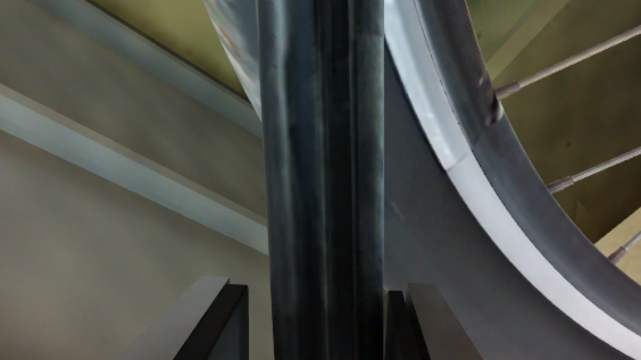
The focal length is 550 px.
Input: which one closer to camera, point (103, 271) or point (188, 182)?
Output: point (103, 271)
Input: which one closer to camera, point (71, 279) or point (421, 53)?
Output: point (421, 53)
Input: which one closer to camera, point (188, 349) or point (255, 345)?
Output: point (188, 349)
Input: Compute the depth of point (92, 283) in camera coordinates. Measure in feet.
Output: 4.8
